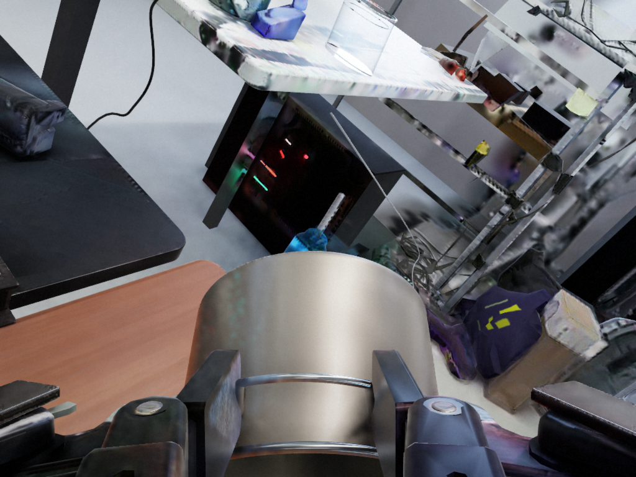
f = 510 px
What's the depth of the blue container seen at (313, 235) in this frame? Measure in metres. 1.613 m
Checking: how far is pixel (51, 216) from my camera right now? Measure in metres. 0.382 m
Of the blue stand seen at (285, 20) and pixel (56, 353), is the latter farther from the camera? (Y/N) N
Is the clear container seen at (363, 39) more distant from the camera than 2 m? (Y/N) N
